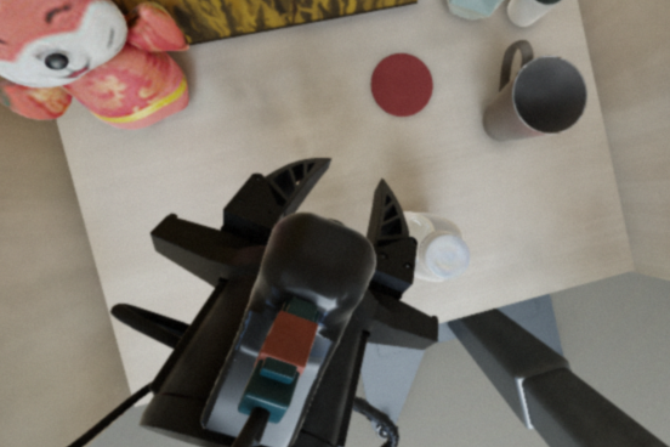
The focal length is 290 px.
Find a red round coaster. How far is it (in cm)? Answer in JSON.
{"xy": [410, 92], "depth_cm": 41.2}
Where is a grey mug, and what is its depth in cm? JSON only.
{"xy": [538, 102], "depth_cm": 39.1}
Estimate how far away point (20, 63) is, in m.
0.238
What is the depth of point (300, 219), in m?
0.085
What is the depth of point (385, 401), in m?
1.129
